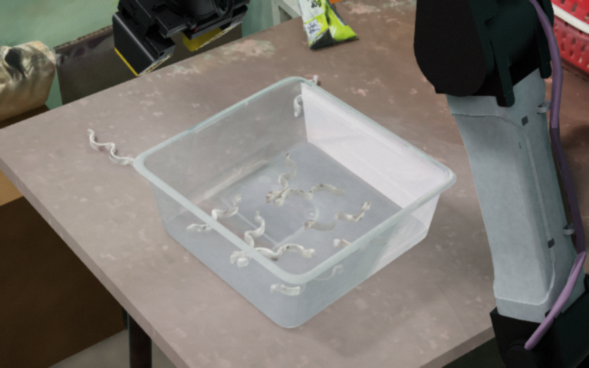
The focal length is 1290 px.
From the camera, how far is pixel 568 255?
1006 mm

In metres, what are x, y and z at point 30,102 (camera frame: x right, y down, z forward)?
(-0.399, -0.123, 1.950)

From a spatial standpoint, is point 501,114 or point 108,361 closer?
point 501,114

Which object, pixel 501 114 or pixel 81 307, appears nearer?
pixel 501 114

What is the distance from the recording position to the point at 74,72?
1.978 metres

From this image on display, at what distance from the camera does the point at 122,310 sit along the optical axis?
215.8cm

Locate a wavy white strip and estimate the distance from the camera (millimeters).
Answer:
(114,158), 1365 millimeters

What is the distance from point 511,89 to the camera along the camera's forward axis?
92.6cm

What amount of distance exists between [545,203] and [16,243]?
108.3 cm

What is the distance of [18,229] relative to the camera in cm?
186.8

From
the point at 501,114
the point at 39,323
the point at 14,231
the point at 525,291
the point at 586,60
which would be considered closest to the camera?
the point at 501,114

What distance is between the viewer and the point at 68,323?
6.681 feet

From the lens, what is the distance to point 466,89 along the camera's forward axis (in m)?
0.925

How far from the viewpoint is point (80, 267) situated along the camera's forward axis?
1.985 metres

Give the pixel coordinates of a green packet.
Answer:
[317, 27]

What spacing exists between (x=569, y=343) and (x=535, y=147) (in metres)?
0.163

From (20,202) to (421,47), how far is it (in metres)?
1.035

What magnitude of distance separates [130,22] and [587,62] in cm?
60.8

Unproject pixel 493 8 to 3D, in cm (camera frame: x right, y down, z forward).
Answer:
(13.9, -12.3, 90.5)
